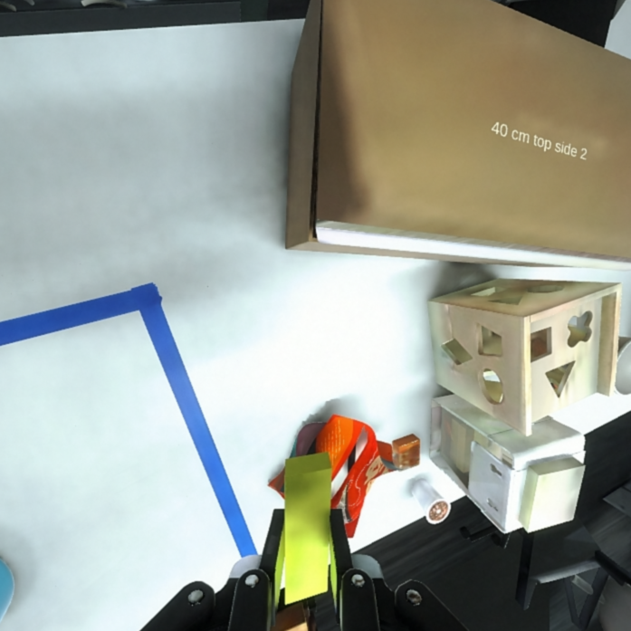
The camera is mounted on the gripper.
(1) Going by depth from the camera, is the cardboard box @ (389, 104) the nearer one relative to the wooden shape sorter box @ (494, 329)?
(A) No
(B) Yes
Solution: B
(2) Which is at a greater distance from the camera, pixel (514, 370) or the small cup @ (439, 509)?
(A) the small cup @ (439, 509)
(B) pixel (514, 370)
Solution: A
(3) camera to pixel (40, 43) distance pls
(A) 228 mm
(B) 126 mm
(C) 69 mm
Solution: A
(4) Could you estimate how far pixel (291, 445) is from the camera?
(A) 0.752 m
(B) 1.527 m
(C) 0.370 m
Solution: C
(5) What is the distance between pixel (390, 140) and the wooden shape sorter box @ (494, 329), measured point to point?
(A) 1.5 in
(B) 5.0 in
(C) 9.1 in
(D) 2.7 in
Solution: C
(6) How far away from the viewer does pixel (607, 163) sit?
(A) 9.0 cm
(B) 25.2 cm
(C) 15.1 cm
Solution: B
